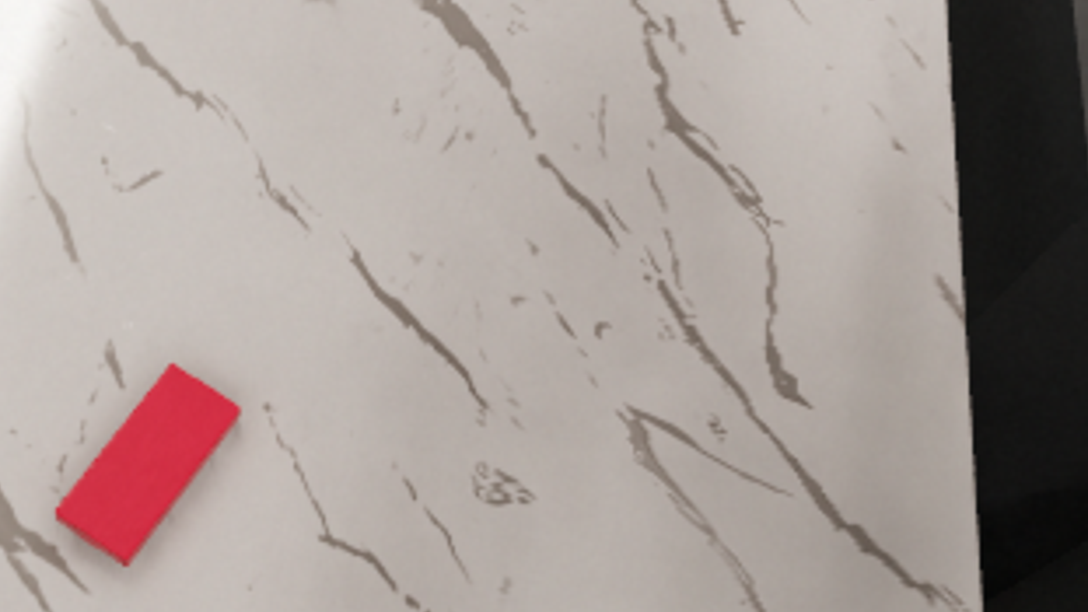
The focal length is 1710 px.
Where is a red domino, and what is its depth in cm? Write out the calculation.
Pixel: (169, 463)
Opposite edges: (87, 543), (206, 384)
Size in the image = sqrt((206 - 87)^2 + (543 - 384)^2) = 199 px
Real size ≈ 4.5 cm
Distance = focal length * real size / size in the image = 1710 * 4.5 / 199 = 38.7 cm
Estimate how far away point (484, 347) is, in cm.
41.4
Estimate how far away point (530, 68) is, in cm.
45.2
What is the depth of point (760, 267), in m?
0.436
